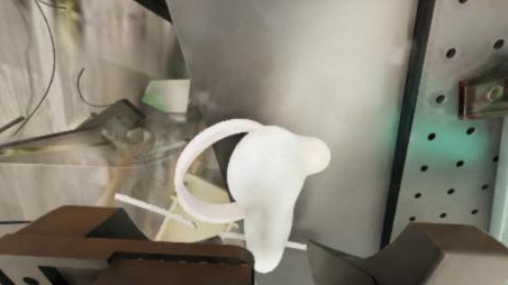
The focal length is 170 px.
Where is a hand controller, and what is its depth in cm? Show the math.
Position in the image: (275, 159)
Endpoints: (175, 173), (294, 206)
Span in the image = sqrt((294 - 175)^2 + (206 - 173)^2) = 123 px
Physical span: about 7.6 cm
Depth = focal length * physical span / span in the image = 170 * 7.6 / 123 = 10.5 cm
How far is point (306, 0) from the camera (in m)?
0.10
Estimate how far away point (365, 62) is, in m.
0.11
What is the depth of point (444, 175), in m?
0.13
